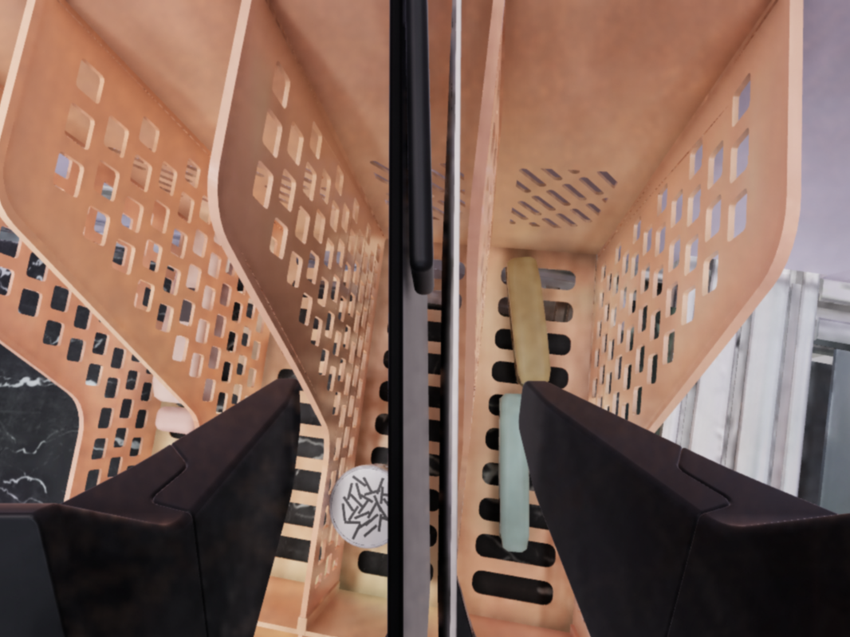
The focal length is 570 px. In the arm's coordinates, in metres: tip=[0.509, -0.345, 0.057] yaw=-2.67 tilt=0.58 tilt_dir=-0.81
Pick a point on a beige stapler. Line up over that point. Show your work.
Beige stapler: at (523, 343)
Going straight down, the gripper lands at: (443, 417)
Offset right in the image: about 0.047 m
Offset up in the image: about 0.053 m
Image right, in the arm's axes = (cos(yaw), sin(yaw)) = (cos(-2.67), sin(-2.67)) = (-0.891, -0.454)
Image up, in the arm's axes = (-sin(yaw), cos(yaw)) = (0.454, -0.891)
Move = offset right * image right + offset up * image up = 0.047 * (-0.891, -0.454) + 0.053 * (0.454, -0.891) = (-0.018, -0.069) m
New position = tip + move = (0.509, -0.345) + (-0.018, -0.069) = (0.491, -0.414) m
Length of the move = sqrt((-0.018)^2 + (-0.069)^2) = 0.071 m
Lined up before moving (within 0.02 m)? 0.071 >= 0.02, so no
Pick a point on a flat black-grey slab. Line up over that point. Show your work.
Flat black-grey slab: at (413, 80)
Going straight down, the gripper lands at: (443, 417)
Offset right in the image: about 0.001 m
Offset up in the image: about 0.070 m
Image right, in the arm's axes = (cos(yaw), sin(yaw)) = (cos(-2.67), sin(-2.67)) = (-0.891, -0.454)
Image up, in the arm's axes = (-sin(yaw), cos(yaw)) = (0.454, -0.891)
Move = offset right * image right + offset up * image up = 0.001 * (-0.891, -0.454) + 0.070 * (0.454, -0.891) = (0.031, -0.063) m
New position = tip + move = (0.509, -0.345) + (0.031, -0.063) = (0.540, -0.408) m
Length of the move = sqrt(0.031^2 + (-0.063)^2) = 0.070 m
Lined up before moving (within 0.02 m)? 0.070 >= 0.02, so no
